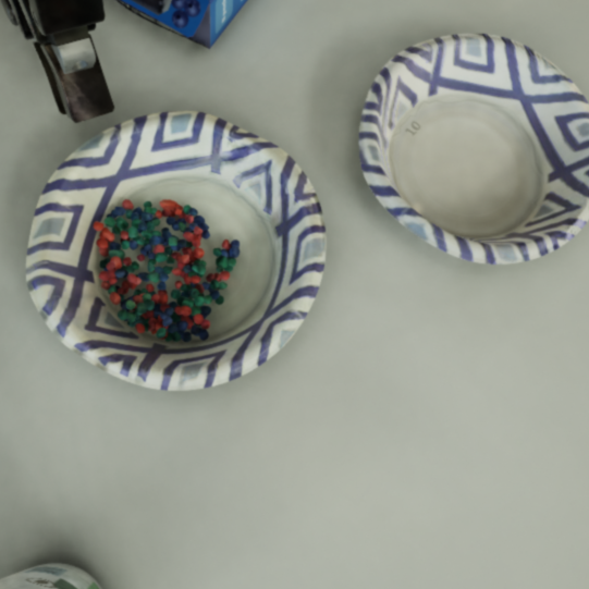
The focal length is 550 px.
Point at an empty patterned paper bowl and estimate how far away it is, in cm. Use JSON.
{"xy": [443, 126], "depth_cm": 36.2}
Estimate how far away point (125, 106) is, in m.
0.341
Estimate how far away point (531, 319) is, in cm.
33.1
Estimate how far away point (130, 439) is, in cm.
28.5
